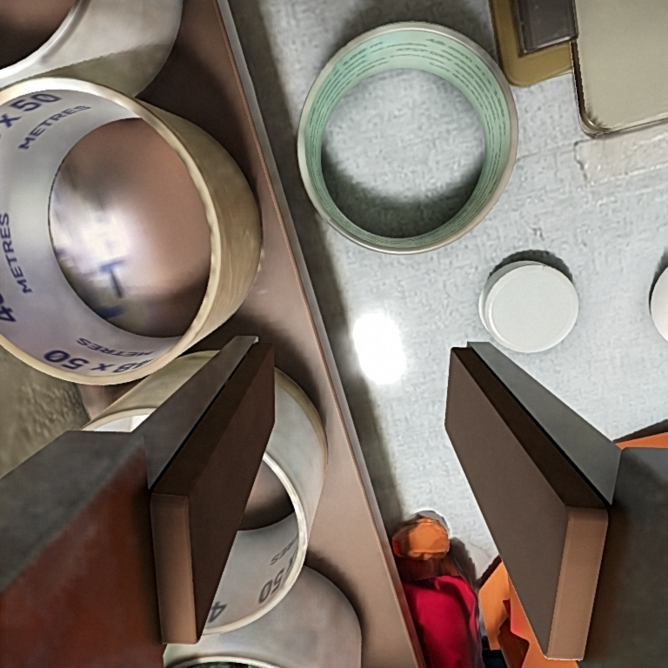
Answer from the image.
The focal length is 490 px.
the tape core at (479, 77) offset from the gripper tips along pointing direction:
4.9 inches.
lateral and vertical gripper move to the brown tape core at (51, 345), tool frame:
3.8 inches to the left, then 0.5 inches down.
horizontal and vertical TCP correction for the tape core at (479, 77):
1.8 inches to the right, then 3.0 inches up.
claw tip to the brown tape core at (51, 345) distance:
4.6 inches.
